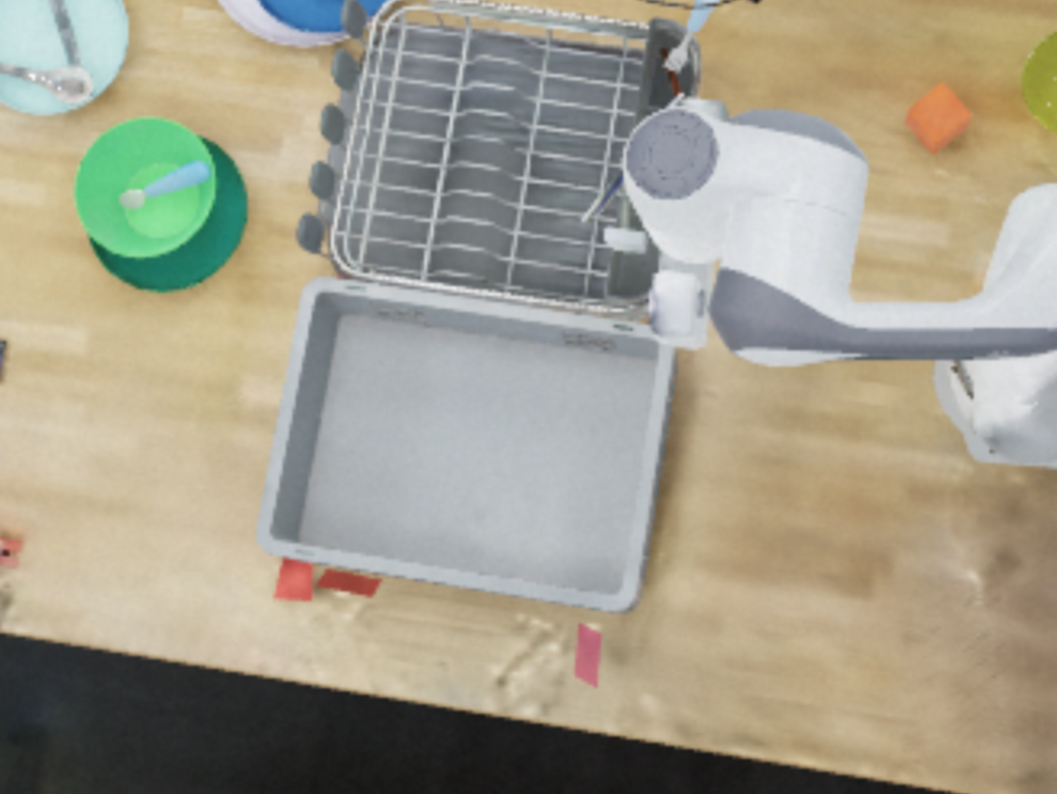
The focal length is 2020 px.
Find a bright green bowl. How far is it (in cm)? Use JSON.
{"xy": [139, 152], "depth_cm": 227.0}
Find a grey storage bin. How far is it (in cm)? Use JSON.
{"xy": [531, 435], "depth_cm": 218.9}
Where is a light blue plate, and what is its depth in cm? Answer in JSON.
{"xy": [94, 36], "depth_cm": 232.8}
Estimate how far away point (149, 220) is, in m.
2.271
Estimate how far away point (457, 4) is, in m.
2.208
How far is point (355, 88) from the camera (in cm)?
227.3
